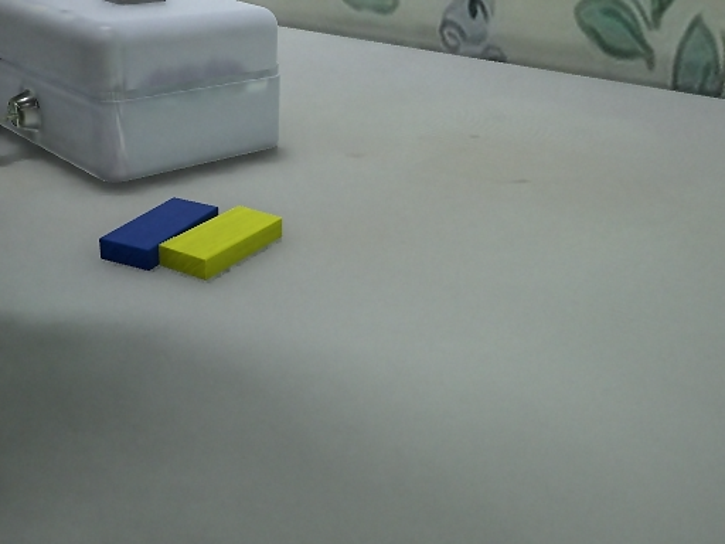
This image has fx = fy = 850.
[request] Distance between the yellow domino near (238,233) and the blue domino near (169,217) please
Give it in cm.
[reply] 2.7 cm.
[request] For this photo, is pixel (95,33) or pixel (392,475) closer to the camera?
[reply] Pixel (392,475).
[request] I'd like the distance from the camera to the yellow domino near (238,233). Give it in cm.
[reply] 28.2 cm.
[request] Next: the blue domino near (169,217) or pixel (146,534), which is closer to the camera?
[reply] Pixel (146,534).
